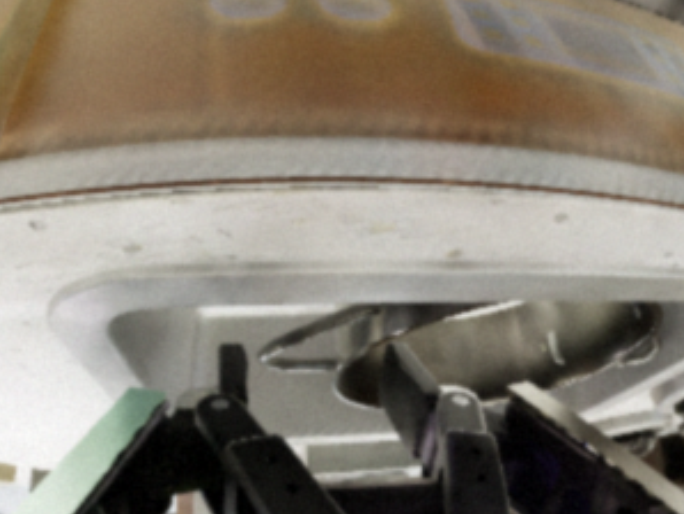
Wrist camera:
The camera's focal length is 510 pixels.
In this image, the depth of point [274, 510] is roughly 3.0 inches.
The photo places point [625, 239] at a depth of 4.0 inches.
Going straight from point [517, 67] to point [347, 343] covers 3.9 inches.
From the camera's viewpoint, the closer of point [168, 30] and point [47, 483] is point [47, 483].
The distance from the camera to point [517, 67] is 4.5 inches.
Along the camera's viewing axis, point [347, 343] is 6.6 inches out.
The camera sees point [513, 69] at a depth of 4.4 inches.
